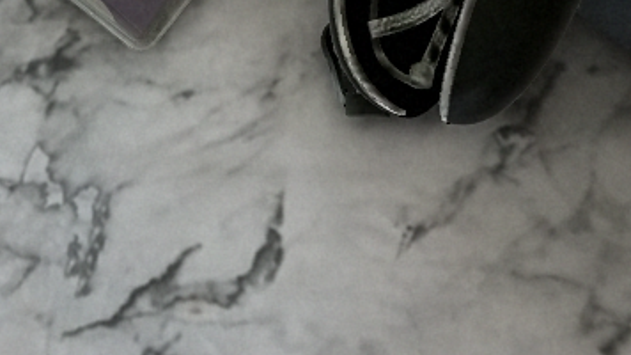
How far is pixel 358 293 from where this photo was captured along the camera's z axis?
30.8 centimetres

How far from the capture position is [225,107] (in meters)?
0.338

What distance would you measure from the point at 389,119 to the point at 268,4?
82 millimetres

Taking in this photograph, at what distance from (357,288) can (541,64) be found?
11.5 centimetres

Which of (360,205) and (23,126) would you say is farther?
(23,126)

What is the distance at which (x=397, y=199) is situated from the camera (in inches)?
12.36

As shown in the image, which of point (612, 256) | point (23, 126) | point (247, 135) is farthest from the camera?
point (23, 126)

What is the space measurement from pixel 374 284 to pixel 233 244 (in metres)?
0.066

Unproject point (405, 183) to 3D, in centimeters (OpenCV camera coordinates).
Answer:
(3.8, 0.3, 31.5)

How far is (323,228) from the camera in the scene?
1.040 ft

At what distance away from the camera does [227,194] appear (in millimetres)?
329

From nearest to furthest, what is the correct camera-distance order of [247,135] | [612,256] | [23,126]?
[612,256]
[247,135]
[23,126]

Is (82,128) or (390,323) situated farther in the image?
(82,128)

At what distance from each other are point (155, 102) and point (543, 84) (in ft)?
0.576

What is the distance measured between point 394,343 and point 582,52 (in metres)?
0.144

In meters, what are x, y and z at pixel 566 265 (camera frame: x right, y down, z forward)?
(0.099, 0.035, 0.296)

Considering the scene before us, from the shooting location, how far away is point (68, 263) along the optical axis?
1.101 ft

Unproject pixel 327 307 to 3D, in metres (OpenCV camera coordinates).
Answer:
(0.005, 0.056, 0.309)

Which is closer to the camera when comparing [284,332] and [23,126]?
[284,332]

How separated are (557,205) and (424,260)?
2.26 inches

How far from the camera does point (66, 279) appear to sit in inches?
13.15

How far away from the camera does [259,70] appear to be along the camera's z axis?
1.113ft

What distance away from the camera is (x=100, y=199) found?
0.340m
